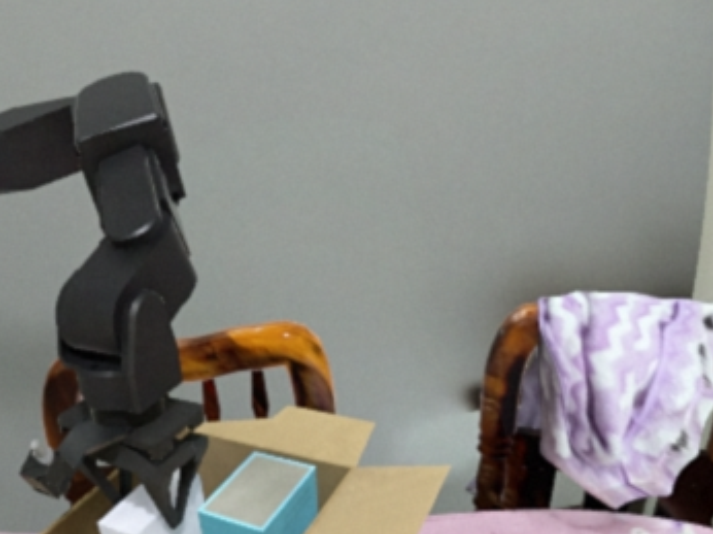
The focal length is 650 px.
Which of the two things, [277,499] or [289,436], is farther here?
[289,436]

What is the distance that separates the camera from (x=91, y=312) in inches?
16.07

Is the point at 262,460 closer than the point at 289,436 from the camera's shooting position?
Yes

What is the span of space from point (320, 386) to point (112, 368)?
35.6cm

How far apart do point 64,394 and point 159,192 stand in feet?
1.21

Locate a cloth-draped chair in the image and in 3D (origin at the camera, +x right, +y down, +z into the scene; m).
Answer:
[662, 376], at (0.355, 0.114, 0.685)

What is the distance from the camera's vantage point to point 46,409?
0.72 metres

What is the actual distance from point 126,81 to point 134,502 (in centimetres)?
42.3

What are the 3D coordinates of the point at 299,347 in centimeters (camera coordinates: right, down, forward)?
(-6.4, 9.1, 72.9)

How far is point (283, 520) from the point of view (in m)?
0.47

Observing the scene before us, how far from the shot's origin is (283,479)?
1.646 feet

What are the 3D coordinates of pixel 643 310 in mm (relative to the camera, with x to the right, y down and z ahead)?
(350, 43, 738)

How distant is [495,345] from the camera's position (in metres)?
0.78

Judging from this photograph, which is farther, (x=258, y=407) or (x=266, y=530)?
(x=258, y=407)

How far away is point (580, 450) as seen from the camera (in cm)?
69.7

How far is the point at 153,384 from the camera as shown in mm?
431

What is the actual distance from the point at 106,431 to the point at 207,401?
0.33m

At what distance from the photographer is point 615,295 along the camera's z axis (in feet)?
2.55
